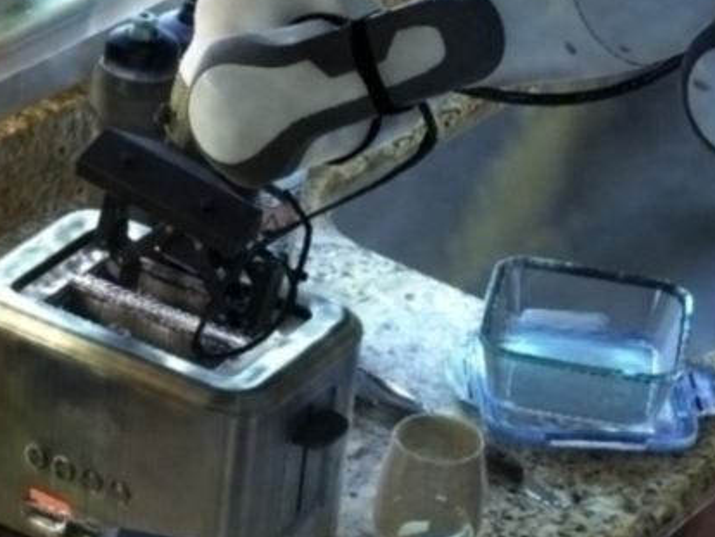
Q: The surface at (x=225, y=423) — depth?
1. 1.1 m 2. 2.4 m
A: 2. 2.4 m
Q: What's nearer the camera in this picture, the surface at (x=292, y=442) or the surface at (x=679, y=156)?
1. the surface at (x=292, y=442) 2. the surface at (x=679, y=156)
A: 1. the surface at (x=292, y=442)
Q: How much distance lies between the surface at (x=679, y=156) and the clear glass food container at (x=638, y=356), point to point?
1. 0.8 m 2. 0.3 m 3. 0.5 m 4. 0.2 m
A: 1. 0.8 m
Q: Camera distance of the surface at (x=401, y=373)?
1. 0.9 m 2. 1.6 m 3. 4.9 m 4. 2.8 m
A: 4. 2.8 m
